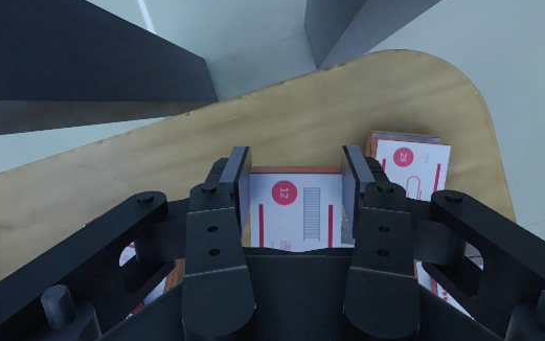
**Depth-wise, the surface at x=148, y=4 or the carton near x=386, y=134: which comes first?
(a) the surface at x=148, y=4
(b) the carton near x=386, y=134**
(b)

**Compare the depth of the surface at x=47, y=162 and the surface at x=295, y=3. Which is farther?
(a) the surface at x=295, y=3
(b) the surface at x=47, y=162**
(a)

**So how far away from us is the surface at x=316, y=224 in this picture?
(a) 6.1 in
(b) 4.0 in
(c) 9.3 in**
(a)

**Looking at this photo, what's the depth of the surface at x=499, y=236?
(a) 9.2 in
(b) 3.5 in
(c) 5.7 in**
(b)

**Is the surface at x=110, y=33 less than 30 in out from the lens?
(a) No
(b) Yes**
(b)

